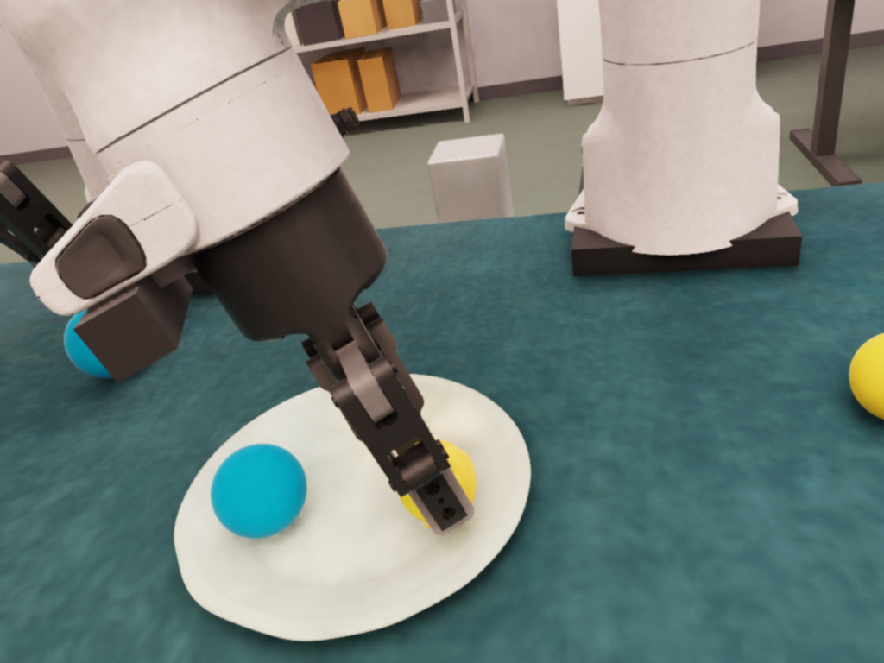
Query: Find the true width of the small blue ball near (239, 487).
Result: 5 cm
